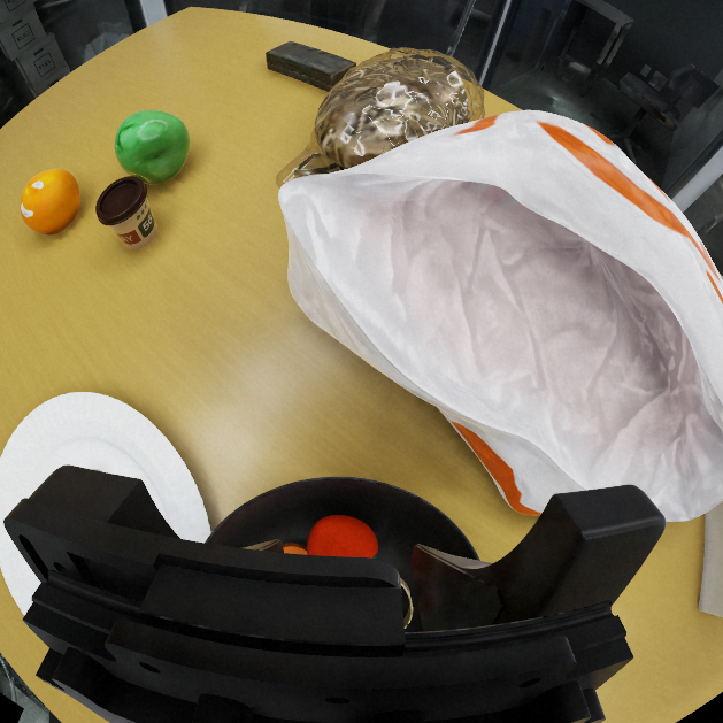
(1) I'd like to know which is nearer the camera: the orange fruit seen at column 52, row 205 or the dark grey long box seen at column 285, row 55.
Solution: The orange fruit.
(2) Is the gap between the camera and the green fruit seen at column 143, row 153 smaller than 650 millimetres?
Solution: Yep.
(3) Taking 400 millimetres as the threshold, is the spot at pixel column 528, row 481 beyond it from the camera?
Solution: Nope.
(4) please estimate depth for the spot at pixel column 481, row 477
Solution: About 261 millimetres.
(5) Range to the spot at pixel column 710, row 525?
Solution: About 241 millimetres.
